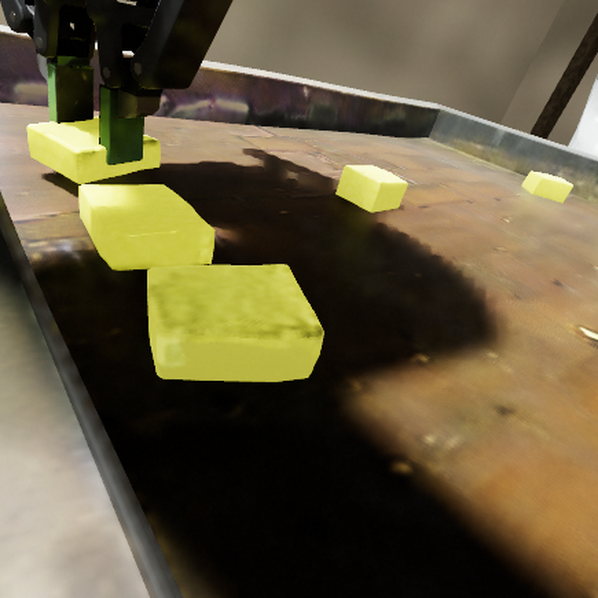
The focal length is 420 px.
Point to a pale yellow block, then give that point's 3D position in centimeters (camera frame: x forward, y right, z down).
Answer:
[356, 180], at (29.0, 3.9, -8.0)

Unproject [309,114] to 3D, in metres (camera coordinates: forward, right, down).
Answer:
(0.487, 0.012, -0.211)

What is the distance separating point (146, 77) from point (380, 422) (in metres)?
0.169

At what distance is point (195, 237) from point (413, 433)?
4.41 inches

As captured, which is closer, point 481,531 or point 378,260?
point 481,531

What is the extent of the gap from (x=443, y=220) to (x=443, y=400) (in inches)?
7.61

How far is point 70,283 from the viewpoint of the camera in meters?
0.155

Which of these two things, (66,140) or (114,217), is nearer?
(114,217)

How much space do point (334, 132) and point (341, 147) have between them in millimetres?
84

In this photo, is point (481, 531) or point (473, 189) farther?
point (473, 189)

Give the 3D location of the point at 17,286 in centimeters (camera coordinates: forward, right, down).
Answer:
(7.0, -4.7, -0.2)

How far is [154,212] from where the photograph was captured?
17.8 cm

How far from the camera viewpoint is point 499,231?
0.315 metres

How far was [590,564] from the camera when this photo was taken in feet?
0.349

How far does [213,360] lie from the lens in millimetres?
122

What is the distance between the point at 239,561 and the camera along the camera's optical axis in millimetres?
87

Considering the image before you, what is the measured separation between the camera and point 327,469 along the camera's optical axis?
0.366 feet

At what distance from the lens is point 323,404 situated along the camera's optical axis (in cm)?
13.1
